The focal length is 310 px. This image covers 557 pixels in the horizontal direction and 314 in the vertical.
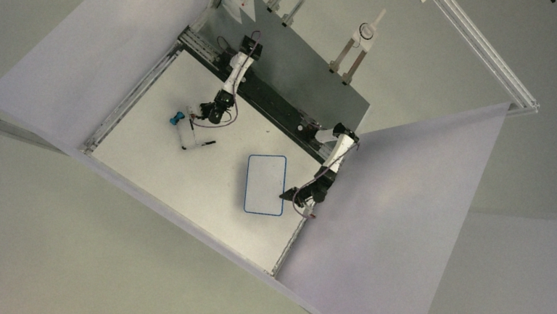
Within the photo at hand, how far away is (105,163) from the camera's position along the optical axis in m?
1.43

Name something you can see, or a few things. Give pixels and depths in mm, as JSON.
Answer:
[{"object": "whiteboard", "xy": [258, 201], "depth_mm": 1552}]

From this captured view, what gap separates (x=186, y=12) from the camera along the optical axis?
56.45 inches

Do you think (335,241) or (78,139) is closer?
(78,139)

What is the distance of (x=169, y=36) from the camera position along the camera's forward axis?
146.7 cm

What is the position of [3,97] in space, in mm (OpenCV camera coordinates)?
(-553, -119, 616)

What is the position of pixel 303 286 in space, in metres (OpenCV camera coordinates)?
(0.124, 0.640, 1.512)

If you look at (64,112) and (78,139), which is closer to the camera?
(64,112)

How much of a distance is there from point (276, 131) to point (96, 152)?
3.044 ft

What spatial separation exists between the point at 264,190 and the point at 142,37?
85.5 cm

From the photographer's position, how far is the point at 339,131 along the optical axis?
1.48m

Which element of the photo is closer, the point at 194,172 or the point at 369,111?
the point at 194,172

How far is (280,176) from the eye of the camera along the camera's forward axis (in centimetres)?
152.8

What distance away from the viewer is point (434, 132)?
1.46 meters

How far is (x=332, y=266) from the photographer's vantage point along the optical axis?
1437 mm

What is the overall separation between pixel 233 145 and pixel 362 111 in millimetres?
942

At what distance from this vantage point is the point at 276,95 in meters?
1.82

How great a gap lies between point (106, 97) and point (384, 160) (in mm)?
1355
